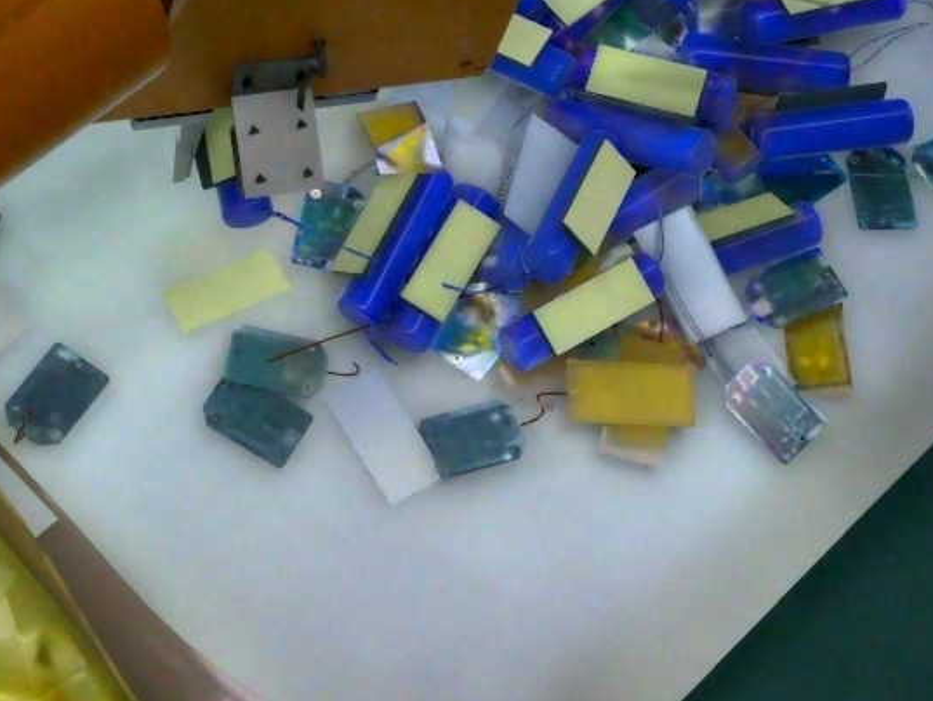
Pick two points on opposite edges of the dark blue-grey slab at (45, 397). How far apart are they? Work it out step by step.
True size ≈ 2.4 cm
Endpoints: (24, 380), (76, 422)
Size in the image = √((76 − 24)² + (422 − 380)²) = 67 px
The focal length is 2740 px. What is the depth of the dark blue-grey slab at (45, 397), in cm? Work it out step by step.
Depth = focal length × true size ÷ size in the image = 2740 × 2.4 ÷ 67 = 98.1 cm
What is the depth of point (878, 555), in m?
1.887
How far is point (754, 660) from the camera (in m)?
1.838
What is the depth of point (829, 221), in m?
1.071
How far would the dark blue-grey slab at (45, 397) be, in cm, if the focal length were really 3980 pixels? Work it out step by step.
Depth = focal length × true size ÷ size in the image = 3980 × 2.4 ÷ 67 = 142.6 cm
